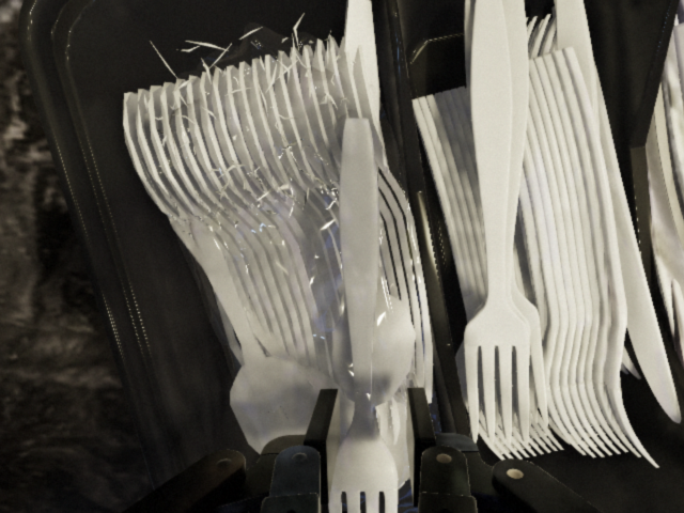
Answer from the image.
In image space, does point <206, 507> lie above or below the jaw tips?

Below.

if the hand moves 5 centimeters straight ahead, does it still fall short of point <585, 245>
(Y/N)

N.

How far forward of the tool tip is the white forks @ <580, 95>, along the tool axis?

About 1.3 centimeters.

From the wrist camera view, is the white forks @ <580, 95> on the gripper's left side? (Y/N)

N.

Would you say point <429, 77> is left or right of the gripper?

Right.

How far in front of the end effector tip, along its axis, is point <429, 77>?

About 5.8 centimeters.

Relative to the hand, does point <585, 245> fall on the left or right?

Right.

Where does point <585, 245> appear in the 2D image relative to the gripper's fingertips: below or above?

Above.

